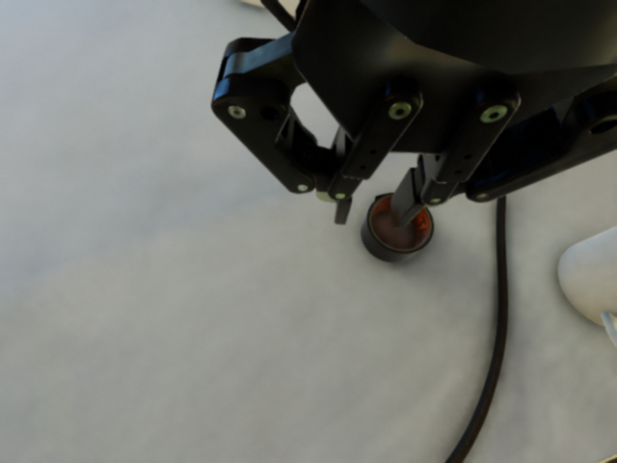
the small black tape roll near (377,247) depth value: 7.4 in.
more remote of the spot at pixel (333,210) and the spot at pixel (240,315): The spot at pixel (333,210).
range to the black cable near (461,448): 5.9 in.
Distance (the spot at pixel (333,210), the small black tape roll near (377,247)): 2.1 in.
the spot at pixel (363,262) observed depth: 8.1 in.
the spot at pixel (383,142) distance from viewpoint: 3.3 in.
